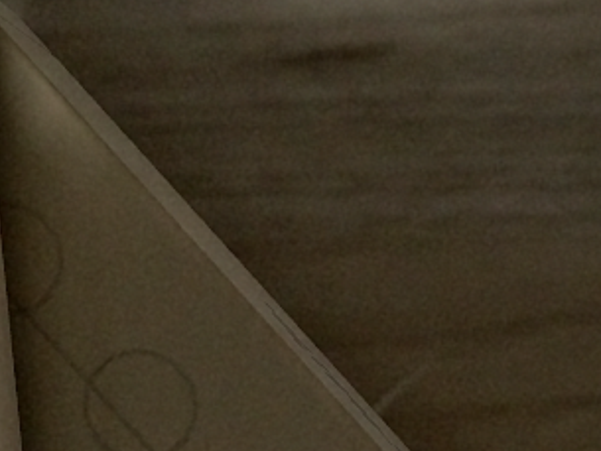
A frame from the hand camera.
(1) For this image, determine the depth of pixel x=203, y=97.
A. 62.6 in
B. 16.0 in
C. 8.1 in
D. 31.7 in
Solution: C
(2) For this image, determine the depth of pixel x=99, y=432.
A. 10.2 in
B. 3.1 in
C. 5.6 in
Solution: C
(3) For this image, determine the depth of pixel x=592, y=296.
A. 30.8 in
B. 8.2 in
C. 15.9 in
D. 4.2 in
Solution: B
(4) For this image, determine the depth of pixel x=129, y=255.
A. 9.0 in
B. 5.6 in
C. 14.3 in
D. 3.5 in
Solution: B
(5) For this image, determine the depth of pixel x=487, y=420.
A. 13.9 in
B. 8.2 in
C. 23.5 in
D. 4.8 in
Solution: B
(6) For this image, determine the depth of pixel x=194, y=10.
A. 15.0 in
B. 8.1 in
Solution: B
